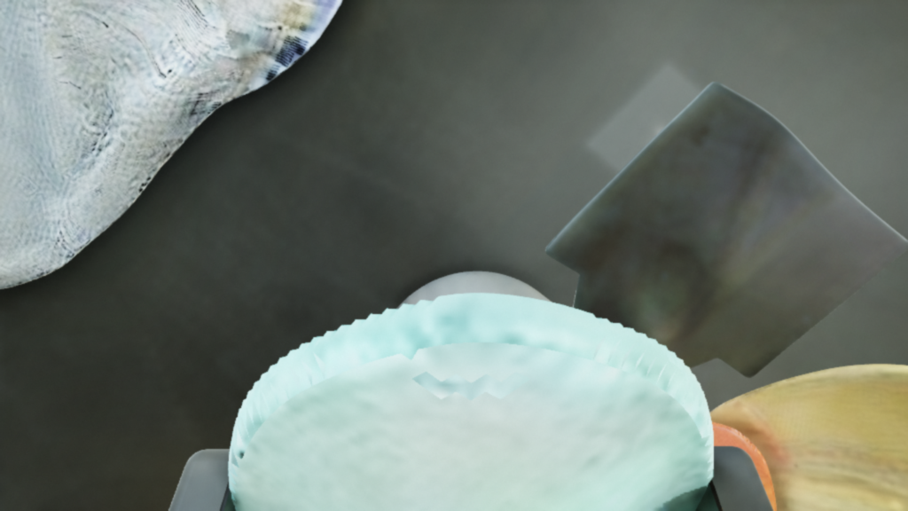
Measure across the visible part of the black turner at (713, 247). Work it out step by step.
True span ~ 8.3 cm
Edges: (628, 162), (802, 336)
Apparent span = sqrt((802 - 628)**2 + (336 - 162)**2) = 246 px
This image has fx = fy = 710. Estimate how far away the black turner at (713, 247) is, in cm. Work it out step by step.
Distance from the camera = focal length * true span / apparent span = 710 * 8.3 / 246 = 24.0 cm
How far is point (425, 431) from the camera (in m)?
0.07
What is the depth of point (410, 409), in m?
0.07
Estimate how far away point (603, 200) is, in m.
0.23
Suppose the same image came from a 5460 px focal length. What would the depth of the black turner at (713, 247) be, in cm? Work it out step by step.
Distance from the camera = focal length * true span / apparent span = 5460 * 8.3 / 246 = 184.2 cm
